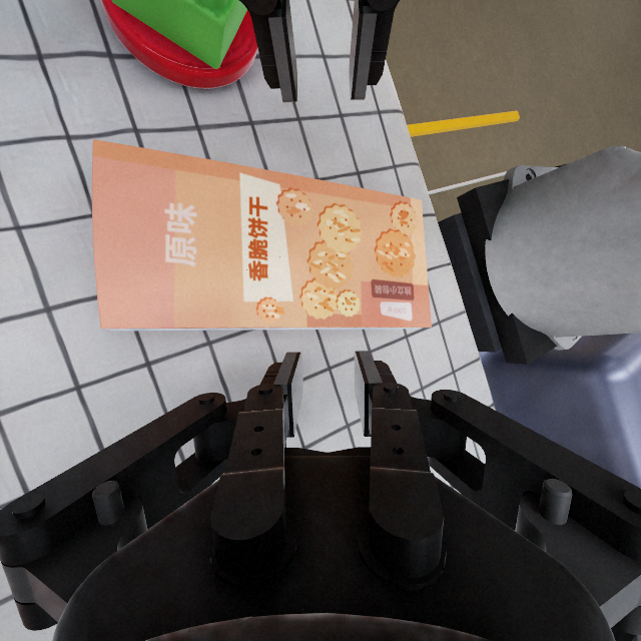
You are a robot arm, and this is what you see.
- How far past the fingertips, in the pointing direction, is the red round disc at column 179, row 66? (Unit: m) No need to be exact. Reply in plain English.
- For the fingertips to be even with the red round disc at column 179, row 66, the arm must advance 0.10 m.
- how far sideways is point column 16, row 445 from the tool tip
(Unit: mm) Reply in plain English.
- Lining my fingers up with point column 16, row 445 takes a sideways move of 169 mm left.
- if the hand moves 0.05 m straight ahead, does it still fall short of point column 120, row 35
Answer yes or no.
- Yes.
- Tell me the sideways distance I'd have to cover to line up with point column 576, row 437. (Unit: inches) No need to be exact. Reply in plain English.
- The lateral move that lines the hand up with point column 576, row 437 is 12 in right.
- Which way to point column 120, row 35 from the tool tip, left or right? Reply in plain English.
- Point column 120, row 35 lies to the gripper's left.
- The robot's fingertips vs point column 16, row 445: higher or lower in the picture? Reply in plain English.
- In the picture, the robot's fingertips appear higher than point column 16, row 445.
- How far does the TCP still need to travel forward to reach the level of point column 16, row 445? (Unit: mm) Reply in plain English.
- Along the gripper's pointing direction, point column 16, row 445 lies ahead of the fingertips by 12 mm.
